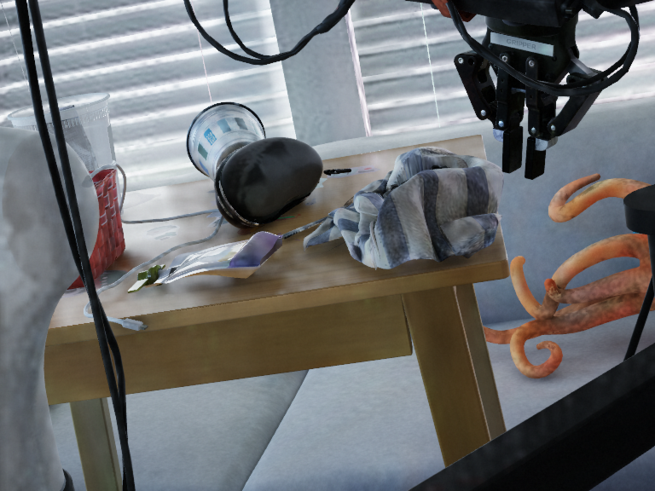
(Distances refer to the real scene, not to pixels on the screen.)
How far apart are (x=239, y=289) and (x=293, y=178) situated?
244mm

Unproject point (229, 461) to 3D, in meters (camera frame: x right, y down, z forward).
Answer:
(-0.157, 0.347, 1.936)

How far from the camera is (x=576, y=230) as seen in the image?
7.456 ft

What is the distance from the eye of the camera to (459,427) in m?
1.060

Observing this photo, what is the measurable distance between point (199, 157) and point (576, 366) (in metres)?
0.905

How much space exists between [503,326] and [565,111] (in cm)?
134.8

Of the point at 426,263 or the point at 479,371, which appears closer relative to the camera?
the point at 426,263

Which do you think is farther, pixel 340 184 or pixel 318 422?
pixel 318 422

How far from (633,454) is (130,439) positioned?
1.714m

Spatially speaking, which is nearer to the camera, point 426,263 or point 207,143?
point 426,263

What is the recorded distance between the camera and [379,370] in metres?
2.179

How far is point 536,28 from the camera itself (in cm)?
93.8

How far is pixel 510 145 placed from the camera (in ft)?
3.335

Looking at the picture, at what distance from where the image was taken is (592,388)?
420mm

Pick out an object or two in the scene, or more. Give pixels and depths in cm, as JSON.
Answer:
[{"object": "white charging cable", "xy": [217, 229], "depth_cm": 122.8}, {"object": "striped cloth", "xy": [464, 227], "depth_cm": 99.3}, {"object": "black glasses case", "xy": [251, 187], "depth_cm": 120.7}]

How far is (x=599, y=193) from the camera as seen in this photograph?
2.069 metres

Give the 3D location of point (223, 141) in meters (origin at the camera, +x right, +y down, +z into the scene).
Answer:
(-0.117, -0.116, 1.347)

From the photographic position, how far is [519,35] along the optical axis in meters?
0.945
